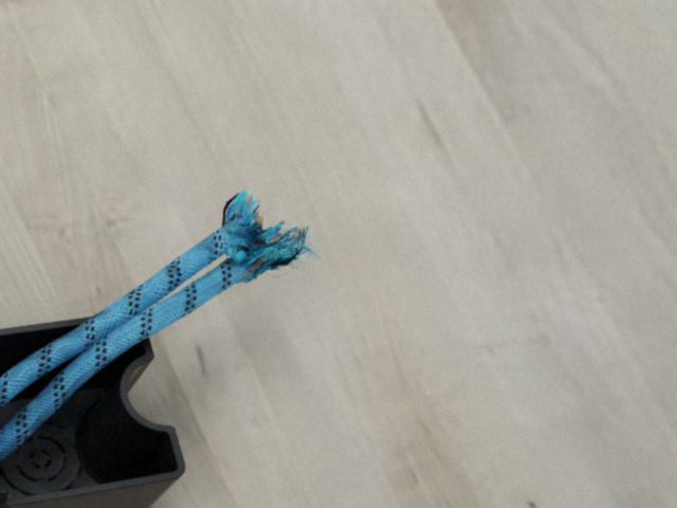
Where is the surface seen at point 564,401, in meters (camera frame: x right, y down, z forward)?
(0.126, 0.082, 1.248)

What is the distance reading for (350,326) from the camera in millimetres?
1242

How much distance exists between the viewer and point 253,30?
1333mm

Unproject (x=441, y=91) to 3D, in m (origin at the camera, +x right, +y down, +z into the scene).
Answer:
(0.062, -0.097, 1.341)

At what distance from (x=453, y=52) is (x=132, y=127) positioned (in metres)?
0.210

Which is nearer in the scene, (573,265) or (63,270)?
(63,270)

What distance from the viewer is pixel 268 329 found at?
1229 millimetres

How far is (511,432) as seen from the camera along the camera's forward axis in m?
1.230

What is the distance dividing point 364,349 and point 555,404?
0.365 ft

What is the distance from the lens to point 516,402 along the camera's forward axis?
4.070ft

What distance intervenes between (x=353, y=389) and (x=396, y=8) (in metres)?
0.267

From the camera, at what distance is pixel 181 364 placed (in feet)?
3.954

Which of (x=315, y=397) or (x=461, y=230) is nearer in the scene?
(x=315, y=397)

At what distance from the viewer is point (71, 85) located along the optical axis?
1283 millimetres

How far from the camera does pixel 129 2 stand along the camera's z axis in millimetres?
1323

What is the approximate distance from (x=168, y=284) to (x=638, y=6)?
1.383 feet
